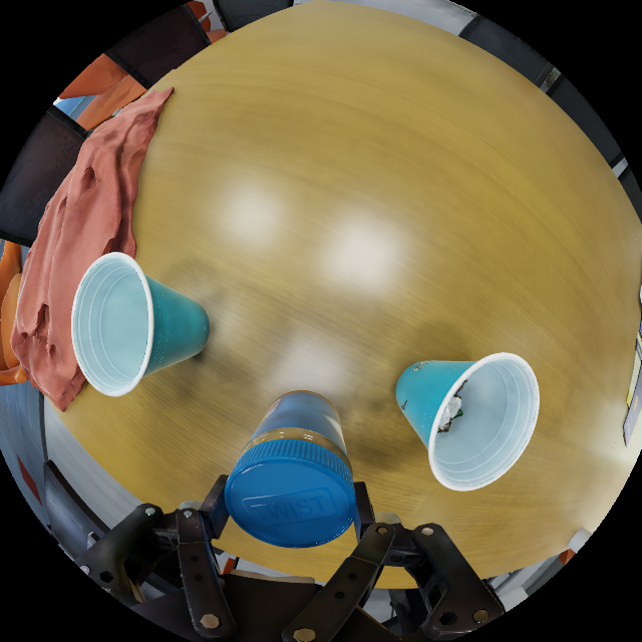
If I'm looking through this camera, how far away is the teal cup located at (166, 327), in m? Round it. Answer: 0.13 meters
Find how much deeper the surface at (366, 56) is than the surface at (98, 351) in this image. (in m) Round it. Answer: 0.12 meters
Could you check which is nearer to the camera, the surface at (172, 341) or the salmon-pink cloth located at (109, 167)? Answer: the surface at (172, 341)
Which is closer to the camera if you compare the surface at (504, 414) and the surface at (559, 392)? Answer: the surface at (504, 414)
From this vantage point, how far off is the surface at (251, 183), in m? Round it. Answer: 0.24 meters
Looking at this photo, what's the depth of the surface at (319, 264), in m? Round it. Answer: 0.23 meters
